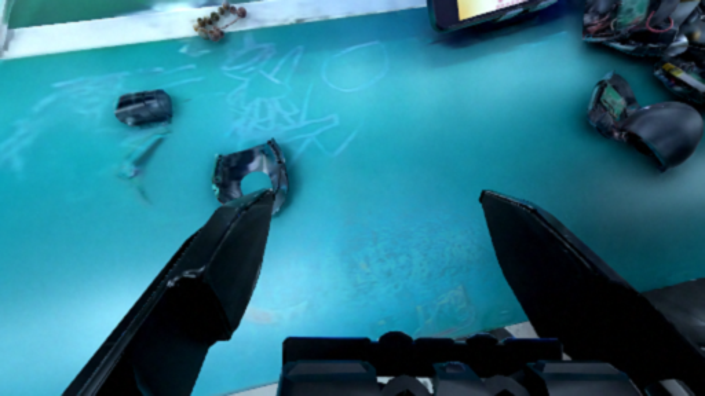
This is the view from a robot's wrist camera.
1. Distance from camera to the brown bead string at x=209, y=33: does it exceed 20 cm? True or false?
true
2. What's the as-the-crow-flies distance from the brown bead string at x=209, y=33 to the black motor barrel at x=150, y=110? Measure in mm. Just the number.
91
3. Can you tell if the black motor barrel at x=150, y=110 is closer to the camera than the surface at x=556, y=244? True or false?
false
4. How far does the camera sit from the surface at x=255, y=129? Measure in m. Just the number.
0.220
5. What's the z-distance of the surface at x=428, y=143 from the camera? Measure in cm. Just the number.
22.0
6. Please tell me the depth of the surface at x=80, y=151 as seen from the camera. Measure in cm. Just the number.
20.9
